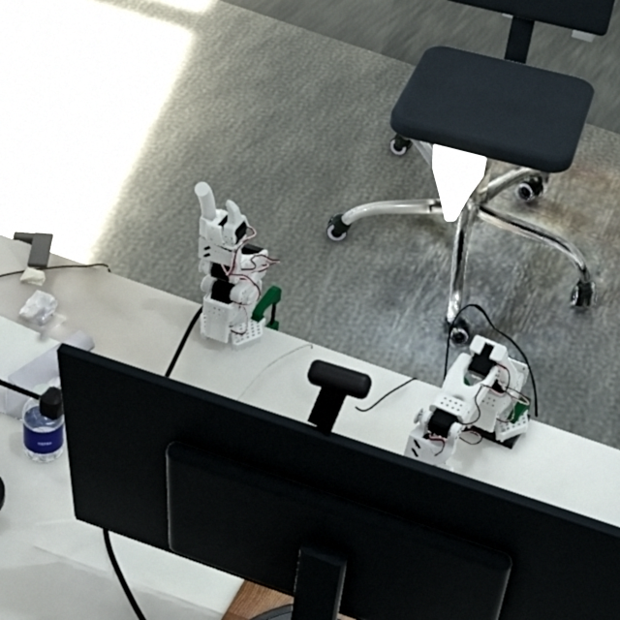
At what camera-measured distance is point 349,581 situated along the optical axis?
69.86 inches

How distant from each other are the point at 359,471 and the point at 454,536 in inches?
5.12

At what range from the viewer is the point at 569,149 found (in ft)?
11.80

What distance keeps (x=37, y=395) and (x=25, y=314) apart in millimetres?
532

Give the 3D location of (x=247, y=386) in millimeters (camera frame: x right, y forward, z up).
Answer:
(-95, 2270, -116)

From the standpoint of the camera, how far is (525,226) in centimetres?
386.8

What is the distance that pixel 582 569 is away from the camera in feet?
5.35

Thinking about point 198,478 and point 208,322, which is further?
point 208,322

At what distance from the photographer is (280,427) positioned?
5.441 feet

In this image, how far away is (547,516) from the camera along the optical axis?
62.68 inches

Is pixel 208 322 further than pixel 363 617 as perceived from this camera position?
Yes

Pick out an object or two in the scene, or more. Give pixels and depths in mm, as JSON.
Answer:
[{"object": "white robot arm component", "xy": [236, 215], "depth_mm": 2236}, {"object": "chair", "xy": [468, 129], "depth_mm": 3622}, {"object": "black monitor", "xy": [392, 546], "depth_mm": 1694}]

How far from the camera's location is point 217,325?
2381mm

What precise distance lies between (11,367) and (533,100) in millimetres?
1874

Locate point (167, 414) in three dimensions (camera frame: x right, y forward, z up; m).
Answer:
(-0.165, 1.719, -0.120)

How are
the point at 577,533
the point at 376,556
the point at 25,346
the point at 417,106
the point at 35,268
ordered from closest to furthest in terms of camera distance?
1. the point at 577,533
2. the point at 376,556
3. the point at 25,346
4. the point at 35,268
5. the point at 417,106

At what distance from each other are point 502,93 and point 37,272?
1.65 meters

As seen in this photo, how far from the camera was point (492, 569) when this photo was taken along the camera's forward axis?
5.425 feet
